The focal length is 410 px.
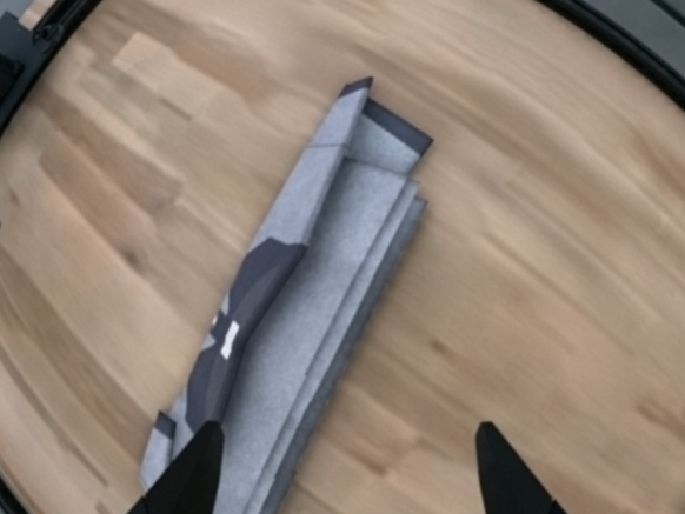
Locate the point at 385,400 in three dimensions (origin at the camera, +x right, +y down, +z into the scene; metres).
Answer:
(0.030, 0.100, 0.272)

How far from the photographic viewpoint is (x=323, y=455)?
10.67 inches

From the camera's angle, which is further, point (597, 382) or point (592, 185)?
point (592, 185)

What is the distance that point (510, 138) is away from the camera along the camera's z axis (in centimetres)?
28.7

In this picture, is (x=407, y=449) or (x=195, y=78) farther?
(x=195, y=78)

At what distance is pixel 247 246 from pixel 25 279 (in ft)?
0.835

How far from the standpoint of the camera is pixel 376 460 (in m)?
0.266

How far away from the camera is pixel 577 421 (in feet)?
0.823

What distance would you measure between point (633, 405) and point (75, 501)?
20.06 inches

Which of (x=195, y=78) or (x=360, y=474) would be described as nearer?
(x=360, y=474)

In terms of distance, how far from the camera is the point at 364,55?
1.021ft

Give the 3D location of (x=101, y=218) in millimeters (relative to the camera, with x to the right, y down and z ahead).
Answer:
(-216, -37, 321)

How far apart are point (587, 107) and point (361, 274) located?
0.240m

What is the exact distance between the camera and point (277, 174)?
0.305m

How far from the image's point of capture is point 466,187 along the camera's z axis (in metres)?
0.286

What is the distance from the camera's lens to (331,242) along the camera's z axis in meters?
0.256

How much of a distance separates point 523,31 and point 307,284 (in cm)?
28.7
